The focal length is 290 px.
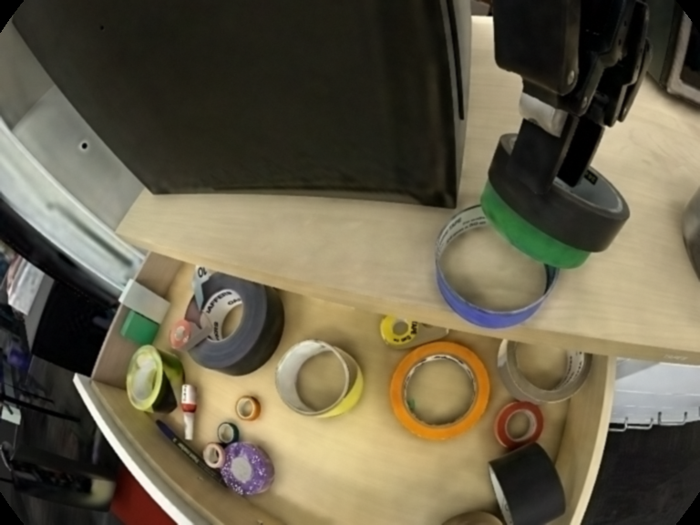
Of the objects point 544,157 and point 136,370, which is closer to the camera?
point 544,157

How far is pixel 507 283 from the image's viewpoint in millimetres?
179

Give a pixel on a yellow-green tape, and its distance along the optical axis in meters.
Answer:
[166,366], 0.359 meters

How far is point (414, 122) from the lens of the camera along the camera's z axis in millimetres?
162

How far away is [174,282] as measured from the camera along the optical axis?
1.671 ft

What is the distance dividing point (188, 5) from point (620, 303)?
35.9 cm

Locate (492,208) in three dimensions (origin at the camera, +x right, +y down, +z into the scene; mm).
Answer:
(88, -34, 162)

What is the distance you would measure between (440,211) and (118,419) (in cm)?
50.8

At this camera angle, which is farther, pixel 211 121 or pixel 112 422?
pixel 112 422

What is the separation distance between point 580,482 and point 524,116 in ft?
0.940

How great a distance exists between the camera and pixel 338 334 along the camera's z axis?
36.1cm

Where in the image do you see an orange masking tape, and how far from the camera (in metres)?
(461, 356), 0.280 metres

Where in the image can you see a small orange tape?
(252, 416)

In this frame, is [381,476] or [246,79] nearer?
[246,79]

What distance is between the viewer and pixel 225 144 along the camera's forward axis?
0.782 feet

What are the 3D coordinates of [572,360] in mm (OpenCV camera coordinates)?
(247, 109, 240)

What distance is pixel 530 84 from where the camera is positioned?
0.074 m

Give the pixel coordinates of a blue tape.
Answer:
(459, 220)

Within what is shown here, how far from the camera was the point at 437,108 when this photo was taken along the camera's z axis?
0.146m

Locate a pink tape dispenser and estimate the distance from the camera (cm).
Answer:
(181, 333), 37.1 cm

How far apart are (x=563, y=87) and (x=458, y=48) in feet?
0.369

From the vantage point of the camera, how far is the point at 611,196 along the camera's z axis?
12.7 centimetres
